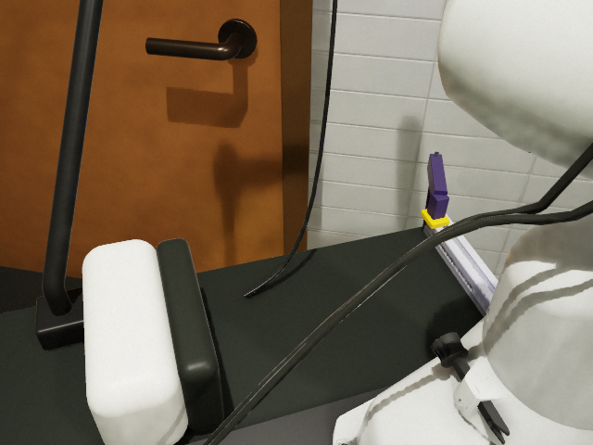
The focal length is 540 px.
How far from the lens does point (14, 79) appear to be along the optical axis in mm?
1018

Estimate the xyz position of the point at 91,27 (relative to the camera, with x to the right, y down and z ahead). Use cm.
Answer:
(-18.4, -17.5, 48.4)

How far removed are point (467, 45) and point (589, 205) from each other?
3.66 inches

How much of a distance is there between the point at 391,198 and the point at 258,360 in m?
0.74

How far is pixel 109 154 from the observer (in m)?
1.09

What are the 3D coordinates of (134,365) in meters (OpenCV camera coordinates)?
(-0.121, 0.107, 0.405)

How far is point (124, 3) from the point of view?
87.7 centimetres

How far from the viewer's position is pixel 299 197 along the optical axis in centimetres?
105.7

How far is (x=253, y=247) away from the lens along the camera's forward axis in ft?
3.92

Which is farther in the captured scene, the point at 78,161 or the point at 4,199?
the point at 4,199

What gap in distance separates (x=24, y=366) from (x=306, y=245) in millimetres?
688

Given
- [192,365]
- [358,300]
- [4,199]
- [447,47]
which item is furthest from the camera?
[4,199]

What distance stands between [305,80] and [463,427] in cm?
65.1

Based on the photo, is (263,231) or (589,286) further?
(263,231)

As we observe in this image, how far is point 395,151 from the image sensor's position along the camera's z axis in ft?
3.67

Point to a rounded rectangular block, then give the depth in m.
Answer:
[158,307], 0.455 m

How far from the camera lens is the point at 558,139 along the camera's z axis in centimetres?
24.5

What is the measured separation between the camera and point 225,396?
49.8 cm
